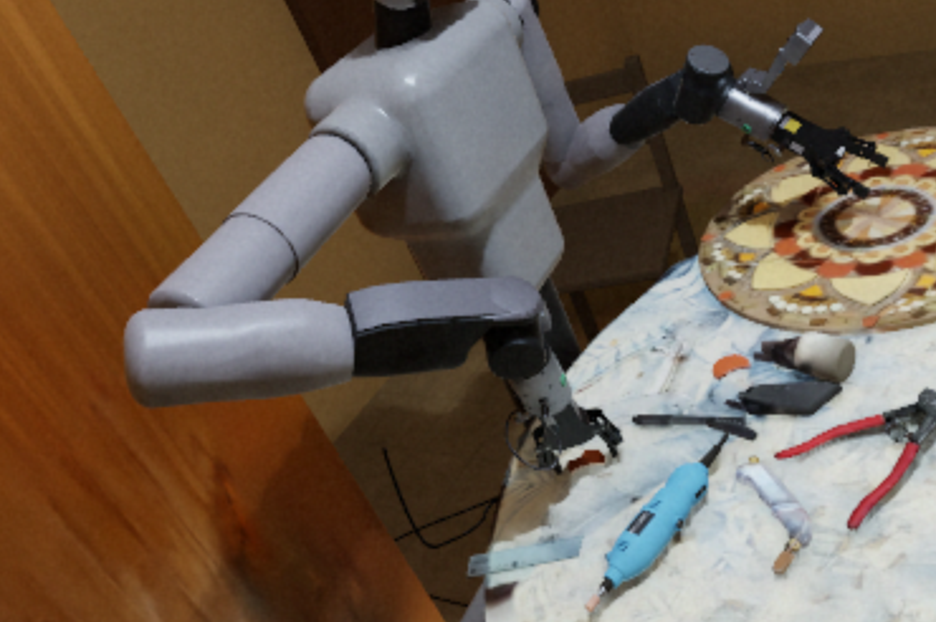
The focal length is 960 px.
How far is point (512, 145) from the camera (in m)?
1.24
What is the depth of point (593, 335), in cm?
275.6
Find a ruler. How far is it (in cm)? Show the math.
Location: (532, 557)
Edges: (468, 567), (581, 545)
Size in pixels = √((581 − 468)² + (567 − 545)²) = 115 px
True size ≈ 13.7 cm
Depth = focal length × true size / size in pixels = 960 × 13.7 / 115 = 114.4 cm
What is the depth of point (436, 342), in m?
0.93
